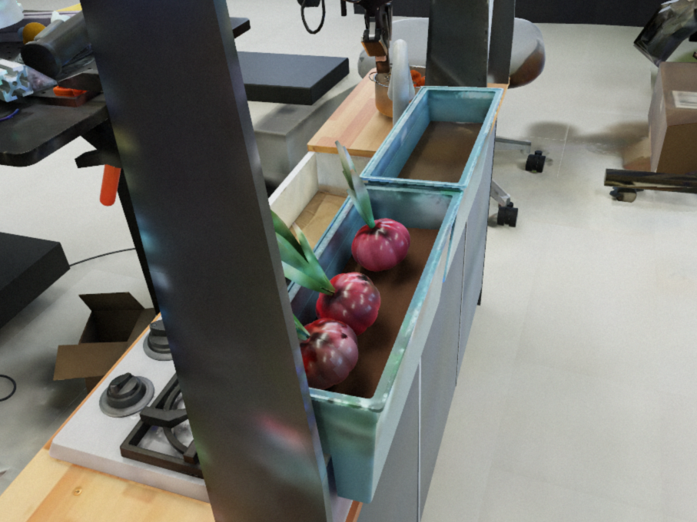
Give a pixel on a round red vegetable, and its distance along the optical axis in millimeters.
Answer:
[384, 249], 497 millimeters

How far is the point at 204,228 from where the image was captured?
291 mm

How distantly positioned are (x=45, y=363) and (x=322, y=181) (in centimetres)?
87.7

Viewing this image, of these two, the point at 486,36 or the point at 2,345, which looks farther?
the point at 2,345

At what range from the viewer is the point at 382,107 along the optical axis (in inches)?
43.34

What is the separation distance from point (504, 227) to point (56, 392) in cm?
127.4

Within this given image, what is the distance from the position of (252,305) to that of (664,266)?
5.270 feet

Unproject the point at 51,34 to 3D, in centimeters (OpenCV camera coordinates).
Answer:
(-44.1, -33.6, 91.4)

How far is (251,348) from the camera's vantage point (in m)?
0.331

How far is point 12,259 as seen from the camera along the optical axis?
62.27 inches

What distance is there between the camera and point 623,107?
2.506 m

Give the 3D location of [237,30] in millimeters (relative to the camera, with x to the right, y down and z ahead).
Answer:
(-206, -426, 1134)

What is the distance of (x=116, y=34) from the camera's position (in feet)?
0.803

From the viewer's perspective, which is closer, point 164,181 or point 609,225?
point 164,181

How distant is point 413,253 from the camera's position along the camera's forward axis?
54.5 centimetres

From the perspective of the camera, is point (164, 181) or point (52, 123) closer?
point (164, 181)

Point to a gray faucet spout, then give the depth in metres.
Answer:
[400,97], 0.754 metres

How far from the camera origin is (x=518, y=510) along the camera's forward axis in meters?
1.103

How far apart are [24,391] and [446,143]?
1.179 m

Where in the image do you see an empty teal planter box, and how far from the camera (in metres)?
[452, 152], 0.702 metres
